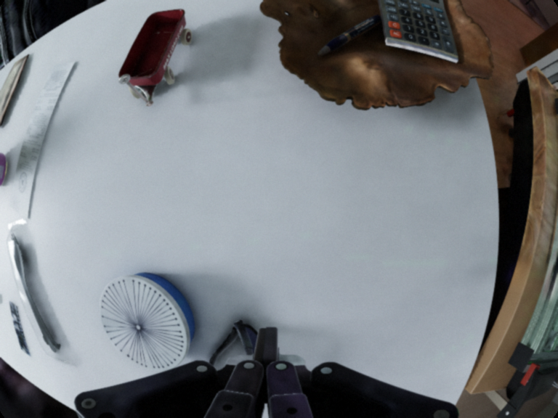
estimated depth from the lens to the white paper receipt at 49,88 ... 21.9cm
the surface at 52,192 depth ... 21.6cm
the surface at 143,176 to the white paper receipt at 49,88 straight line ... 28.2cm
